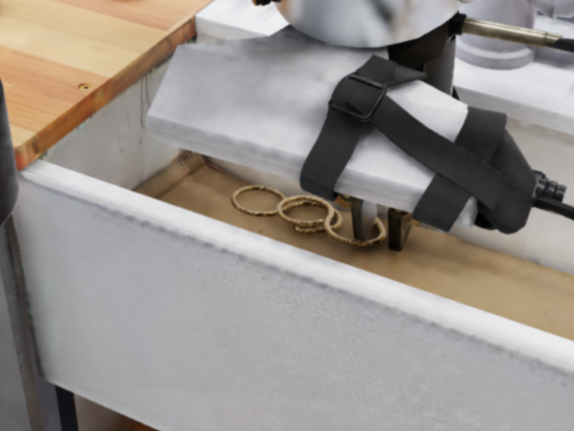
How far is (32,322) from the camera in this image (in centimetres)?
48.2

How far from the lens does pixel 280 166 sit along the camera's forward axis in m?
0.340

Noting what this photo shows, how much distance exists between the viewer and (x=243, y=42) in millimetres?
364

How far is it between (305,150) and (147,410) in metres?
0.212

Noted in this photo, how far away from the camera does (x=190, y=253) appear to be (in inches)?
15.58

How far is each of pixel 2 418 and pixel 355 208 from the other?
245 millimetres

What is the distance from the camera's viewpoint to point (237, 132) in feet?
1.119

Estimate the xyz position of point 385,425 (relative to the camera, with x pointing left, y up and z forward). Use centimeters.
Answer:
(-4.5, -9.5, 40.4)

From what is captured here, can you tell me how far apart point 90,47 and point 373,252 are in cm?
19.5

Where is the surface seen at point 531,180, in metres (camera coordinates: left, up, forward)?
(-0.087, 0.012, 0.316)

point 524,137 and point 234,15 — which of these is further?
point 234,15

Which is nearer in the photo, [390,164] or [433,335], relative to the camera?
[390,164]

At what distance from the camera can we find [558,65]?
1.642ft

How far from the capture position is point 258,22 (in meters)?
0.521

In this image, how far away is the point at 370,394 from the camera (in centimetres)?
39.7

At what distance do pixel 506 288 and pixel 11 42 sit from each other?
0.987 feet

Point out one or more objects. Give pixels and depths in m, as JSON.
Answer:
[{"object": "gold wire hook", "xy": [266, 189], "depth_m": 0.572}]

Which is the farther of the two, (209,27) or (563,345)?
(209,27)
